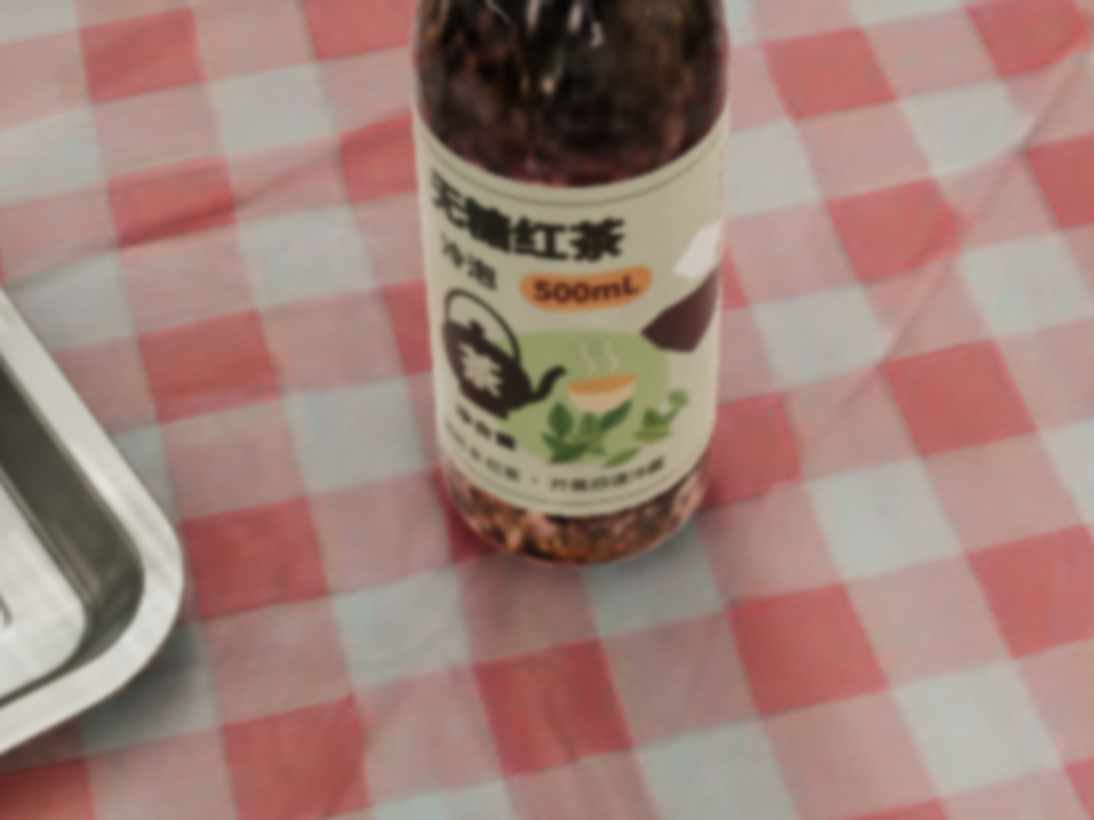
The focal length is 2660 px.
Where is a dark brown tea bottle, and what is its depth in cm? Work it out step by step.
Position in the image: (610, 454)
Endpoints: (427, 282), (720, 282)
Size in the image = 720 - 427 = 293 px
Actual size ≈ 6.3 cm
Depth = focal length · actual size / size in the image = 2660 · 6.3 / 293 = 57.2 cm
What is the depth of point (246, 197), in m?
0.69
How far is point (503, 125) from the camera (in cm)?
51.1
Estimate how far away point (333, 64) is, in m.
0.72
